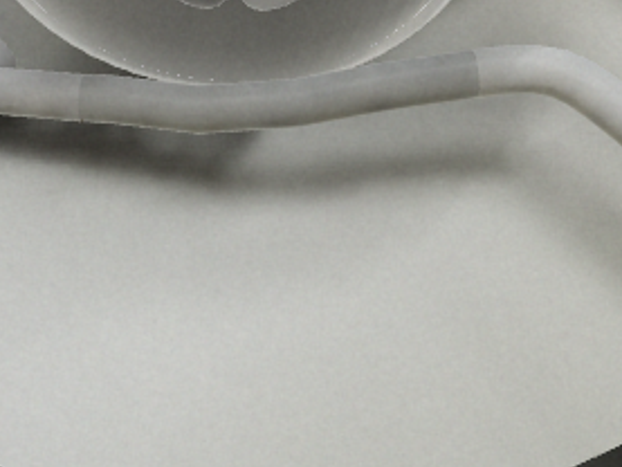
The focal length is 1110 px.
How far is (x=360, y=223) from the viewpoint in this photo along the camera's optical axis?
0.186 m

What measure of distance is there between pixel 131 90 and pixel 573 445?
88mm

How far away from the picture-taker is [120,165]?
18.4 cm

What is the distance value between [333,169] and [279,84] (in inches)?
0.99

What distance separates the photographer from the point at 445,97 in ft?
0.560

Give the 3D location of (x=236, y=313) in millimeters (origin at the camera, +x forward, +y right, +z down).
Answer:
(178, -12, 13)

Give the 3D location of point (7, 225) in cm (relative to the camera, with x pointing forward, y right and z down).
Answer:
(17.8, -4.9, -0.1)

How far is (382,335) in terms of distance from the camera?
179 mm

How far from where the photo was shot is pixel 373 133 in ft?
0.629

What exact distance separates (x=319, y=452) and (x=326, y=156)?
5.0 centimetres

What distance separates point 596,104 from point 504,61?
15 mm

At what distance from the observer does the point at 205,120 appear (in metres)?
0.167

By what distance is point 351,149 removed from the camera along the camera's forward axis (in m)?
0.190

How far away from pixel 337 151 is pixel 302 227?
0.015 meters

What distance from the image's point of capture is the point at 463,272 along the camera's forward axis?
0.185 m

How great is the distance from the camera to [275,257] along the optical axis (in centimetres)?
18.2

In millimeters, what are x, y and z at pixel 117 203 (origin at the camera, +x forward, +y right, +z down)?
(182, -32, -5)
